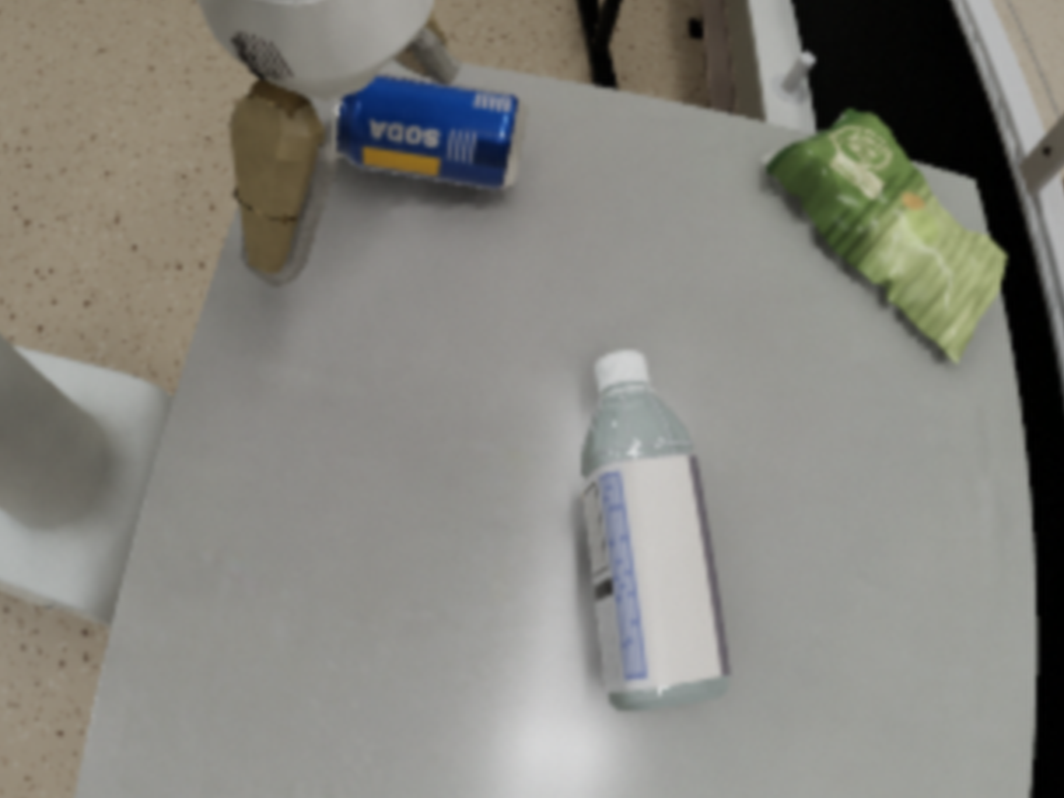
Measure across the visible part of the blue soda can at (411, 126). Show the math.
Actual span ≈ 12.2 cm
Opposite edges: (333, 113), (521, 145)
Apparent span = √((521 - 333)² + (145 - 113)²) = 191 px
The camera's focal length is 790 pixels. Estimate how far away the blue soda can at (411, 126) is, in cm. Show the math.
Depth = focal length × actual span / apparent span = 790 × 12.2 / 191 = 50.5 cm
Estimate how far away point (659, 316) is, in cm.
49.8
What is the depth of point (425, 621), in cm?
40.7
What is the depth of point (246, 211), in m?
0.35
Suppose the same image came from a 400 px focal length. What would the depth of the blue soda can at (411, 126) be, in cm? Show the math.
Depth = focal length × actual span / apparent span = 400 × 12.2 / 191 = 25.5 cm
